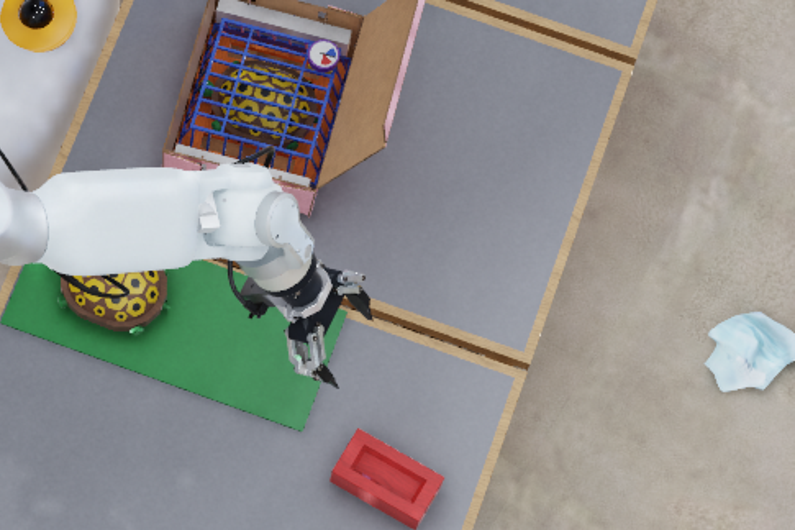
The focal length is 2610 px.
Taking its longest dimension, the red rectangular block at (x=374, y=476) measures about 0.4 ft.
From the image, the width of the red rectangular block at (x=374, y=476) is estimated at 0.2 ft.
